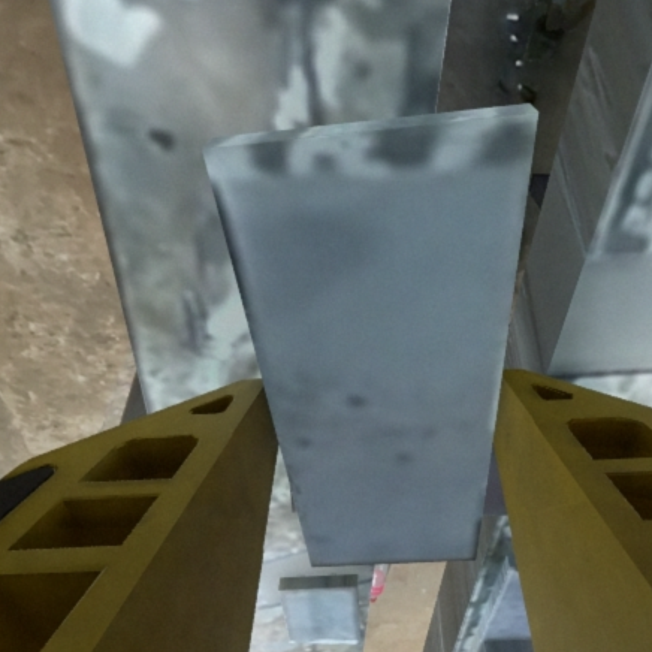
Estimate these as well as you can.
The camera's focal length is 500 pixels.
The lateral move that lines the hand up with the small gray plate at 313,618 is 0.032 metres to the left.
The approach depth from the fingertips to the small gray plate at 313,618 is about 0.035 metres.
